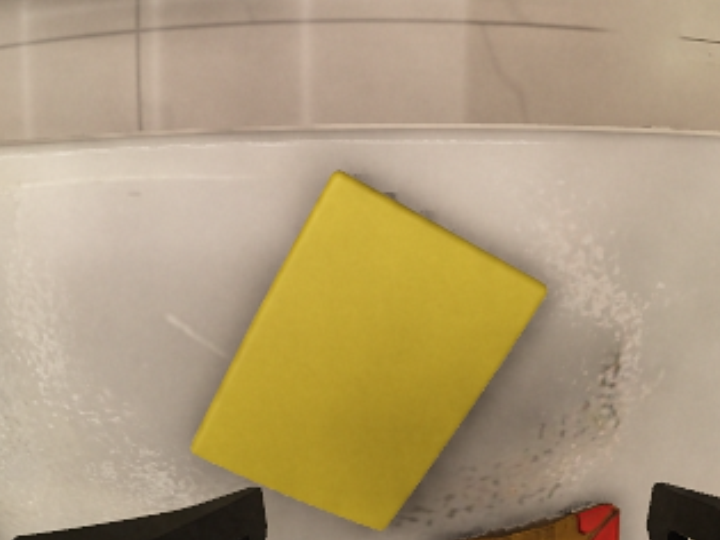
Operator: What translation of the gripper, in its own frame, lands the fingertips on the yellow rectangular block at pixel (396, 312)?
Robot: 0.017 m left, 0.045 m up and 0.032 m forward in the hand's frame.
